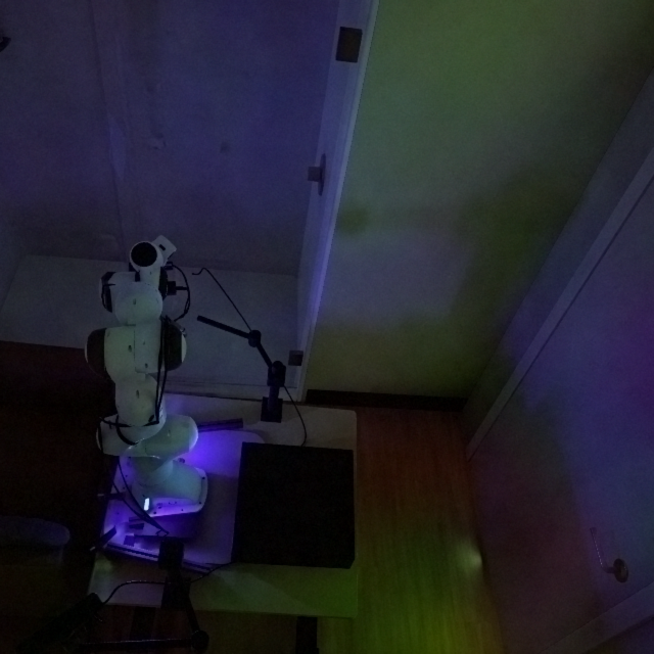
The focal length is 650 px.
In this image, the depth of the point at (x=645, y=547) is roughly 1.7 metres.
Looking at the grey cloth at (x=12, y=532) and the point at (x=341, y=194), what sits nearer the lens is the grey cloth at (x=12, y=532).
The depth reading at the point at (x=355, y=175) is 2.1 metres.
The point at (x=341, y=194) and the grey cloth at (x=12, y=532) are 1.4 metres apart.
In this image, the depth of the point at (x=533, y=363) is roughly 2.5 metres.
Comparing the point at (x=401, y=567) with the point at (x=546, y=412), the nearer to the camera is the point at (x=546, y=412).
